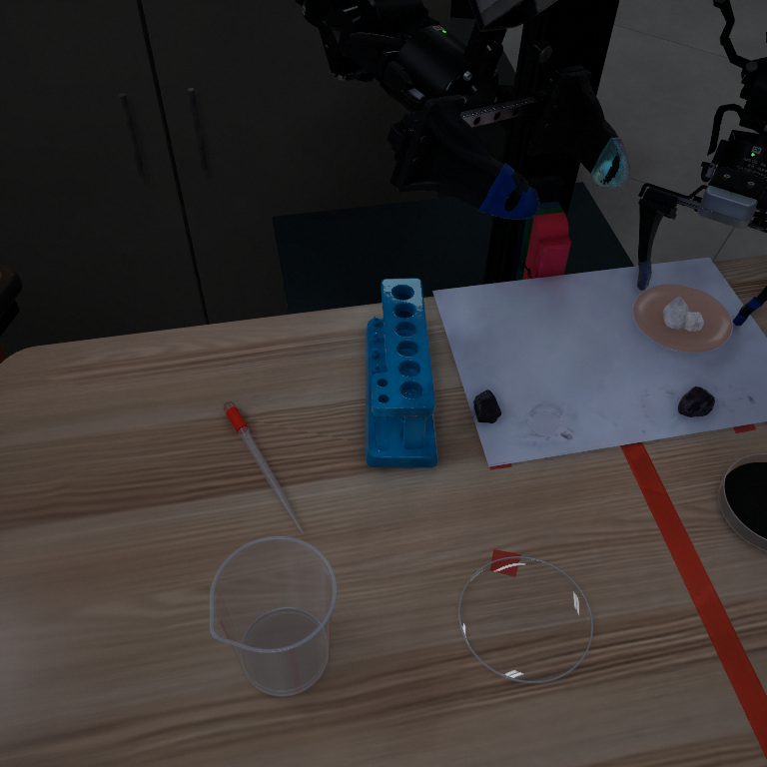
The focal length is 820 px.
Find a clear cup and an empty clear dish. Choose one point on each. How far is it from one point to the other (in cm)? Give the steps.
Clear cup: at (283, 588), depth ~ 56.8 cm
Empty clear dish: at (503, 613), depth ~ 58.6 cm
Difference in the image plane ~ 15.7 cm
Depth difference = 58.6 - 56.8 = 1.8 cm
Distance = sqrt(difference in the image plane**2 + depth difference**2) = sqrt(15.7**2 + 1.8**2) = 15.8 cm
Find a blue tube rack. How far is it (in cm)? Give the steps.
Pixel: (392, 343)
Opposite edges: (401, 278), (401, 467)
Span in pixels = 467 - 278 = 189 px
Actual span ~ 16.7 cm
Depth = focal length * actual span / span in pixels = 820 * 16.7 / 189 = 72.5 cm
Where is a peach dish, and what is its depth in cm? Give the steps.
Pixel: (669, 340)
Opposite edges: (633, 302), (730, 335)
Span in pixels = sqrt((730 - 633)**2 + (335 - 302)**2) = 102 px
Actual span ~ 9.2 cm
Depth = focal length * actual span / span in pixels = 820 * 9.2 / 102 = 74.0 cm
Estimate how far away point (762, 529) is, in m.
0.638
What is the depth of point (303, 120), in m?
1.317
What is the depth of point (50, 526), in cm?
63.6
